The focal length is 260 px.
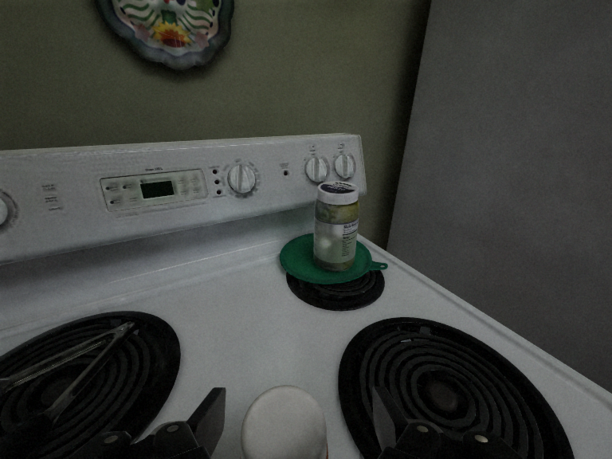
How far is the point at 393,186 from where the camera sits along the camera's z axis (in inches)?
36.24

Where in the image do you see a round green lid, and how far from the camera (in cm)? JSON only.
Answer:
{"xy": [301, 260], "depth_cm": 54.7}

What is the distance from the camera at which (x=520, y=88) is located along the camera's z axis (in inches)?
19.95

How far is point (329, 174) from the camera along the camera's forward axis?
1.874ft

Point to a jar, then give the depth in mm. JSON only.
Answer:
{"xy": [327, 253], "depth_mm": 489}

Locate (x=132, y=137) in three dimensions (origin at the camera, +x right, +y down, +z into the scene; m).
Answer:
(-0.322, -0.171, 0.490)

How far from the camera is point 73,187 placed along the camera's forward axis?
0.372 meters

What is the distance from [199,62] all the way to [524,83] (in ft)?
1.995

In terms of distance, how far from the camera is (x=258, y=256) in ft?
1.882

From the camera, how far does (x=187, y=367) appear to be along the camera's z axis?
0.349m

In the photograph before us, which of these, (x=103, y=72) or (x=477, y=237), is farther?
(x=477, y=237)

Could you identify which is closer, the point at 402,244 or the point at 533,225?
the point at 533,225

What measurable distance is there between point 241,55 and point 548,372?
72.2 centimetres

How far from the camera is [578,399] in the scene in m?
0.318

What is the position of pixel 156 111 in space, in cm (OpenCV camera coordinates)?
(-27.9, -22.0, 49.3)

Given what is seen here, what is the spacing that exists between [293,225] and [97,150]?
38.1 centimetres

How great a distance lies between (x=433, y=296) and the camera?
1.566ft

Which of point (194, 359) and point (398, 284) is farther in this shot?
point (398, 284)

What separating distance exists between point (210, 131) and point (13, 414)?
0.511 metres
